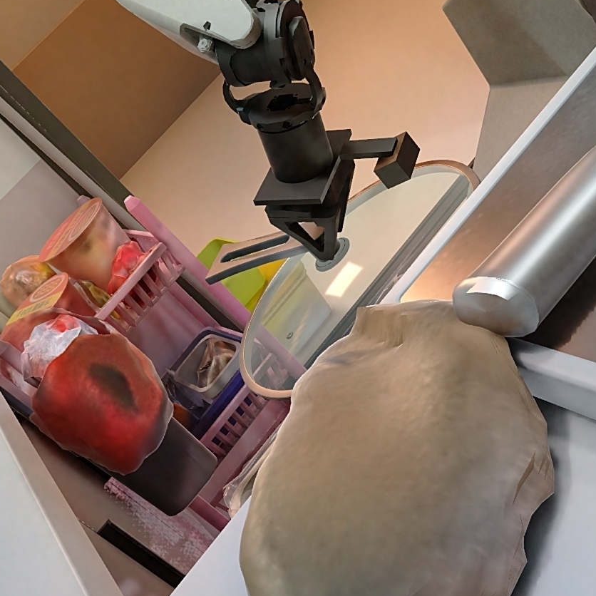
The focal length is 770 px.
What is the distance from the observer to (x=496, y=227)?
0.314 meters

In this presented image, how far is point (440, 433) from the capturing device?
235 mm

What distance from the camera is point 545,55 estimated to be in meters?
1.065

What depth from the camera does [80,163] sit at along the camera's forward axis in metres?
1.478

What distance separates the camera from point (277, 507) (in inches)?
9.67

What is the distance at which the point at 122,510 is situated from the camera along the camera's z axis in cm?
93.6

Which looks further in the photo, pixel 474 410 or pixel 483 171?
pixel 483 171

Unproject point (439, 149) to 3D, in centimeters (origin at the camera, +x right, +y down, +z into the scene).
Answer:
(40.4, -42.5, 223.0)

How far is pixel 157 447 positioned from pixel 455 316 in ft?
2.555

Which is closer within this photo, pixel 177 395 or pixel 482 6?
pixel 482 6

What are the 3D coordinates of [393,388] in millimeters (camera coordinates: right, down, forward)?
(33, 32, 270)

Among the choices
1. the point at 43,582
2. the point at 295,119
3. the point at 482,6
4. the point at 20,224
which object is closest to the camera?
the point at 43,582

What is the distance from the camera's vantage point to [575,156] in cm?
31.3

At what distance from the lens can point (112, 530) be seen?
710 mm

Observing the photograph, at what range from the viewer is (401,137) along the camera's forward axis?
677 millimetres

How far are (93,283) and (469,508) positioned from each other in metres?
1.080

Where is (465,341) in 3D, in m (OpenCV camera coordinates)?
(0.056, 0.015, 0.258)

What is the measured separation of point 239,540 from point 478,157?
3.227ft

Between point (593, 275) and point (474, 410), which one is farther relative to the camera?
point (593, 275)

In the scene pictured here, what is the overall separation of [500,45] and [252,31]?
2.068 ft

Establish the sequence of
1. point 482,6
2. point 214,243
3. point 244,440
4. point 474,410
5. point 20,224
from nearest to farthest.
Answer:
point 474,410
point 482,6
point 20,224
point 244,440
point 214,243

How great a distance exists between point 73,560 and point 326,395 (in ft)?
0.640
